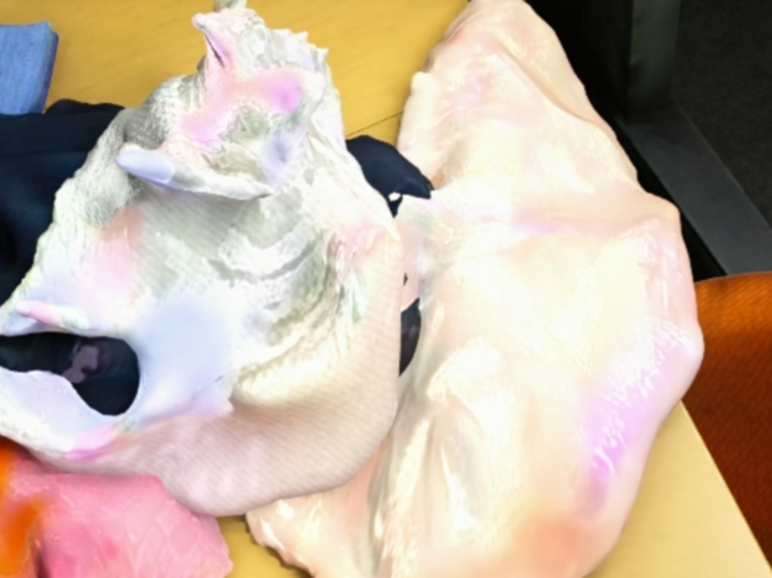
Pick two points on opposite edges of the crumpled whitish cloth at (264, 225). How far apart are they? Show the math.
Actual span ≈ 22.1 cm
Edge pixels: (143, 475), (333, 85)
Span in pixels = √((333 − 143)² + (475 − 85)²) = 434 px
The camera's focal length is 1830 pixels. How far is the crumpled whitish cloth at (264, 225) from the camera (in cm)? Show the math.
Distance = focal length × actual span ÷ span in pixels = 1830 × 22.1 ÷ 434 = 93.2 cm
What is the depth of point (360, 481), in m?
0.915
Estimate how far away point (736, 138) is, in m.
1.789
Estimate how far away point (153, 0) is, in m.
1.058
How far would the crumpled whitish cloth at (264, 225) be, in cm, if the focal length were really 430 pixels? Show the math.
Distance = focal length × actual span ÷ span in pixels = 430 × 22.1 ÷ 434 = 21.9 cm
